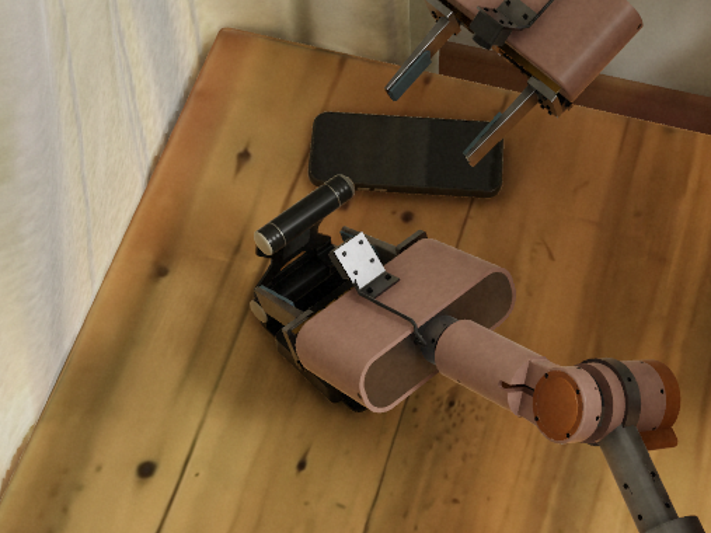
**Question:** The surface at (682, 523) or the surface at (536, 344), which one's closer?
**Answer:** the surface at (682, 523)

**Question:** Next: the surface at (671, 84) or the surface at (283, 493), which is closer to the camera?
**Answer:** the surface at (283, 493)

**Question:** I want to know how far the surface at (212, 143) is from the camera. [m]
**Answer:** around 1.48 m

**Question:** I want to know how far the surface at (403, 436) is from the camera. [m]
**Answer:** around 1.31 m

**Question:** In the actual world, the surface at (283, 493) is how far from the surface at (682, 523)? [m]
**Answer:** around 0.35 m

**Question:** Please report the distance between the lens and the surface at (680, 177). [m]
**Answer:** around 1.45 m

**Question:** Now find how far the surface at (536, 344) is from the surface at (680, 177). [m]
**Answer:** around 0.22 m

